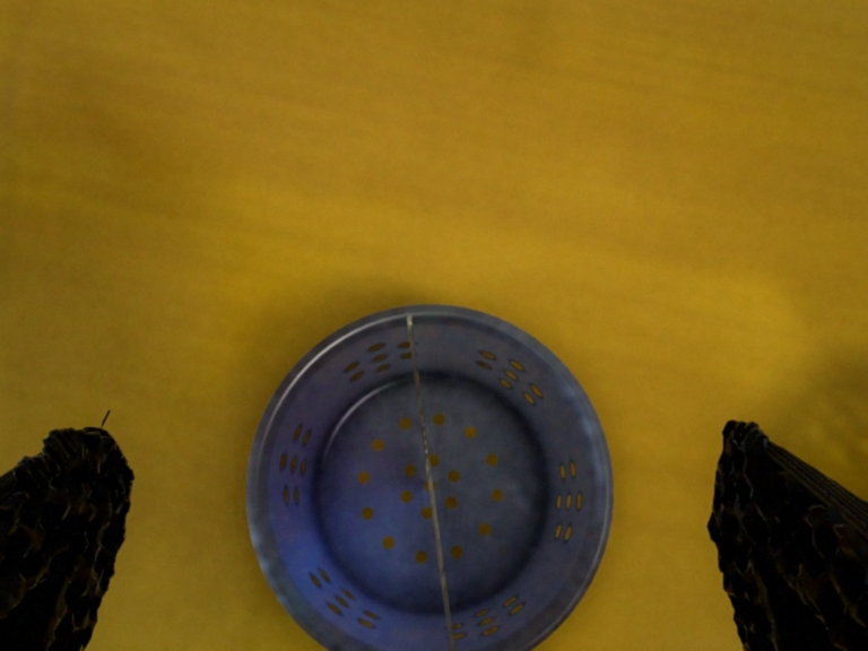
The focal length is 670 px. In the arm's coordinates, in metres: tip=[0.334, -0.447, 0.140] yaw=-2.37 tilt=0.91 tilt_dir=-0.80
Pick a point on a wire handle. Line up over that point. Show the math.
Wire handle: pixel (410, 329)
Where the gripper would land: (422, 479)
Gap right in the picture ≈ -0.002 m
Gap up in the picture ≈ 0.030 m
Picture right, in the arm's axes = (cos(yaw), sin(yaw)) = (cos(-2.37), sin(-2.37)) = (-0.717, -0.697)
Picture up, in the arm's axes = (-sin(yaw), cos(yaw)) = (0.697, -0.717)
Move = gap right × picture right + gap up × picture up = -0.002 × (-0.717, -0.697) + 0.030 × (0.697, -0.717) = (0.022, -0.020) m
Goal = tip + move = (0.334, -0.447) + (0.022, -0.020) = (0.356, -0.467) m
Distance to move = √(0.022² + (-0.020)²) = 0.030 m
Lined up before the move (within 0.02 m)? 0.030 ≥ 0.02, so no
